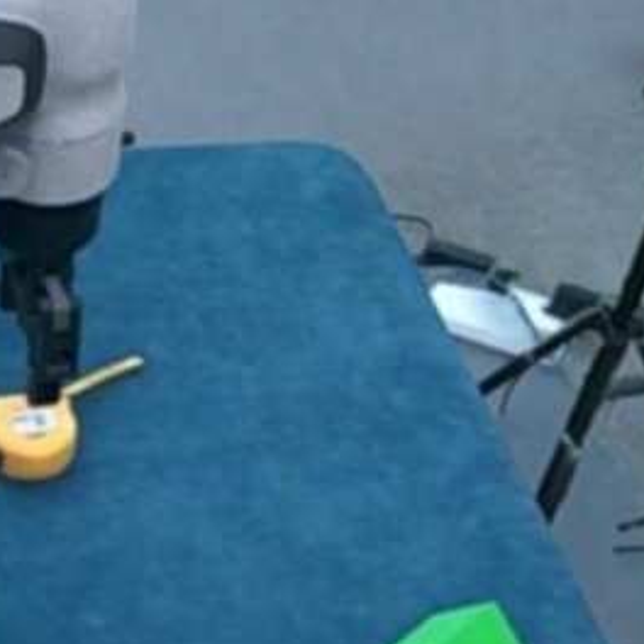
Quick one: the yellow tape measure near [1, 432] or the tripod stand near [618, 311], which is farther out from the camera? Reply in plain English.
Answer:
It would be the tripod stand.
the camera and the spot at pixel [547, 498] more than 5ft apart? Yes or no?
Answer:
Yes.
How far away from the viewer does the spot at pixel [35, 15] sit? Reply in plain English.
Answer:
Around 3ft.
How far is the yellow tape measure near [1, 432] to the tripod stand near [618, 311]? Reply in plain English.
Answer:
Somewhere around 3ft.
The spot at pixel [520, 362] is how far from the spot at pixel [28, 237]? Reply in plain English.
Answer:
I'd say 4ft.
